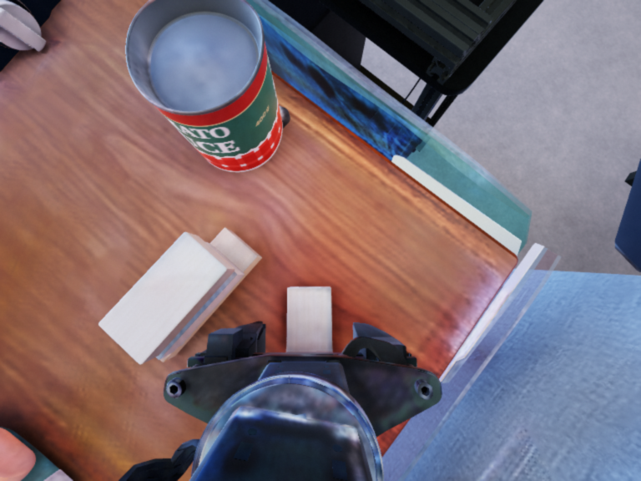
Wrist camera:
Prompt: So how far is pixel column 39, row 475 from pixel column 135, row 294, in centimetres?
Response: ~13.9 cm

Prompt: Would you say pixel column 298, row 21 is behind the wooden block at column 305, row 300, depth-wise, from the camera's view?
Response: yep

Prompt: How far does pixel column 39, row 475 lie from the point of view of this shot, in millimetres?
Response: ~159 mm

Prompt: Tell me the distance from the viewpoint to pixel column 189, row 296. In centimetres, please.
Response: ~13.2 cm

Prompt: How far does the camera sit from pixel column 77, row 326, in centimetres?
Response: ~18.8 cm

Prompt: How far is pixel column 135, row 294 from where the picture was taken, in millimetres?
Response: ~132 mm

